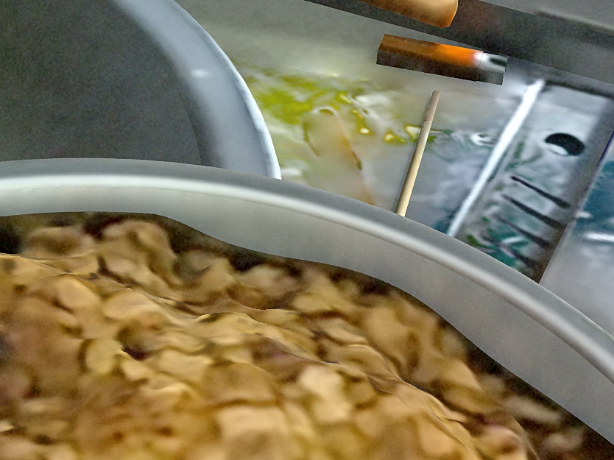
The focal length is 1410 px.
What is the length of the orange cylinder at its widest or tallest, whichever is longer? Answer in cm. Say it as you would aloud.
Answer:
eight centimetres
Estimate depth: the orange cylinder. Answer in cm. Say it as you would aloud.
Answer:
eighty-eight centimetres
